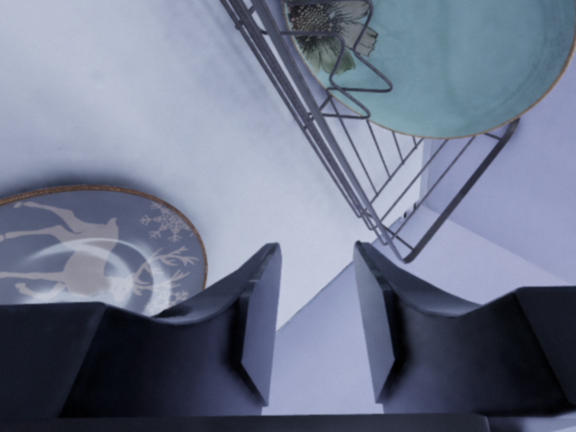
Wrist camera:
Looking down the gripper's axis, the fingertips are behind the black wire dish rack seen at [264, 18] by 9.4 centimeters.
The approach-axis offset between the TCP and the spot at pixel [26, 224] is 5.4 centimeters.
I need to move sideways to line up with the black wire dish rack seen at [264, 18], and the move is 2.4 centimeters to the left.
